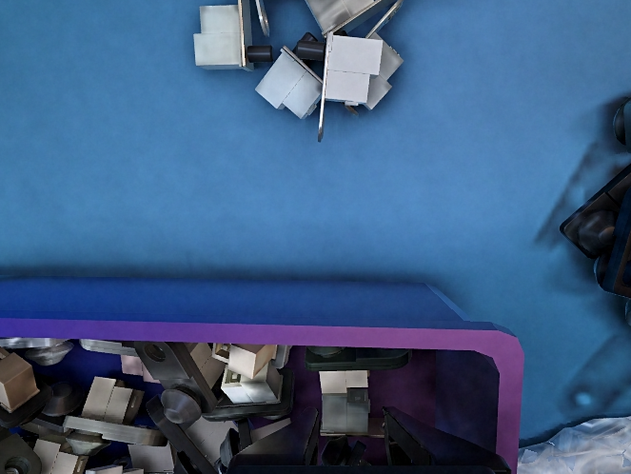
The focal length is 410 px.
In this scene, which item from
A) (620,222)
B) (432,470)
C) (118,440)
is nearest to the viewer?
(432,470)

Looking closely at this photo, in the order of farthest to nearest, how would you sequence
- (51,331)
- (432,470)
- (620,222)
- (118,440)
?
(118,440) → (620,222) → (51,331) → (432,470)

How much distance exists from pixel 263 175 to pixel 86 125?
0.081 metres

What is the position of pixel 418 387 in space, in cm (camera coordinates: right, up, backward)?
(4.9, -7.2, -19.5)

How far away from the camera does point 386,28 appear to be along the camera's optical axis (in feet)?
0.528

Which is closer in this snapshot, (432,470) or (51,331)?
(432,470)

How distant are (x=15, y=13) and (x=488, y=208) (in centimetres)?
21.6

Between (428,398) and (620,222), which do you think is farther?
(428,398)

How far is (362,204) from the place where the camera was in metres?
0.179

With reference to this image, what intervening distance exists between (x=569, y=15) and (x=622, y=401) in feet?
0.567

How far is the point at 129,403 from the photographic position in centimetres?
19.4

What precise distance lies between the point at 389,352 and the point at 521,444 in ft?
0.305

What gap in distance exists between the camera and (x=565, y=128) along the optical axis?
0.164 m

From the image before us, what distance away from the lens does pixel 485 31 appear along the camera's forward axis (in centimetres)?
15.8

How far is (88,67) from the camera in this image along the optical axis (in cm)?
17.6

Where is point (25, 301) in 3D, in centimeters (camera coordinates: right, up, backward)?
(-11.4, -2.5, -16.5)

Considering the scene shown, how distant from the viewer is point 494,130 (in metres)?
0.167

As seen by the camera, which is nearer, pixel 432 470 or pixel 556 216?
pixel 432 470

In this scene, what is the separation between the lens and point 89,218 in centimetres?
19.3

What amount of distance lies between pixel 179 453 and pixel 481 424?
0.135 meters

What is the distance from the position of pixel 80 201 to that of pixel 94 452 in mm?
115

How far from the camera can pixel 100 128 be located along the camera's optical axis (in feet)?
0.597

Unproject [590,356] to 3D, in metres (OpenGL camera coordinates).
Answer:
(0.127, -0.055, -0.187)
